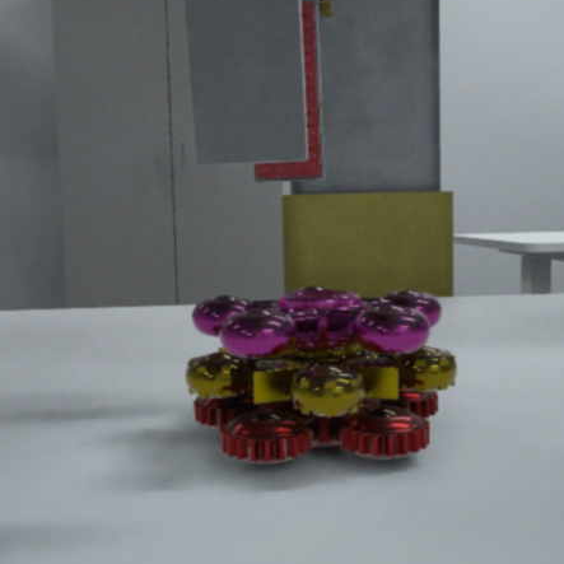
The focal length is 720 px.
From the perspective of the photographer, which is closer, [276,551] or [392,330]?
[276,551]

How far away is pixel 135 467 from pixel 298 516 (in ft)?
0.17

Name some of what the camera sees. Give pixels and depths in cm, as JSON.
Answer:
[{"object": "purple fidget spinner", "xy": [238, 336], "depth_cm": 17.3}]

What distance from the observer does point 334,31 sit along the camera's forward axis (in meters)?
0.57

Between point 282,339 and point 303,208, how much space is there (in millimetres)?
410

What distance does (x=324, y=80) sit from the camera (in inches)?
22.69

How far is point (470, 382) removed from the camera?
0.27 meters

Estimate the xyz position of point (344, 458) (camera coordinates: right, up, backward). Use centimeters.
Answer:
(1.7, -4.7, -19.0)

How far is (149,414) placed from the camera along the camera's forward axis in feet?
0.78

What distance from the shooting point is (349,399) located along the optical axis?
0.559 feet

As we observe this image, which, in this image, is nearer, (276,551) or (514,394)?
(276,551)

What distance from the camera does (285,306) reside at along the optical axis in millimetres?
198

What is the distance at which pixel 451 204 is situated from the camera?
584 mm

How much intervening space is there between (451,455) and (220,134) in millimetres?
105

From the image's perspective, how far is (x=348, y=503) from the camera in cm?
16.1

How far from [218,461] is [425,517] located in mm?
61

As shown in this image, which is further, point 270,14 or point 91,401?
point 91,401

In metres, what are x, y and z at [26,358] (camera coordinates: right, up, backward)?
(-0.120, -0.036, -0.339)
